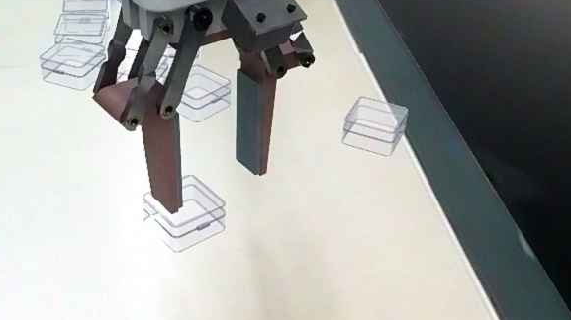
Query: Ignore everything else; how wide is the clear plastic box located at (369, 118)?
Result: 0.042 meters.
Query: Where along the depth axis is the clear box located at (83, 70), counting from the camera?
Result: 0.577 meters.
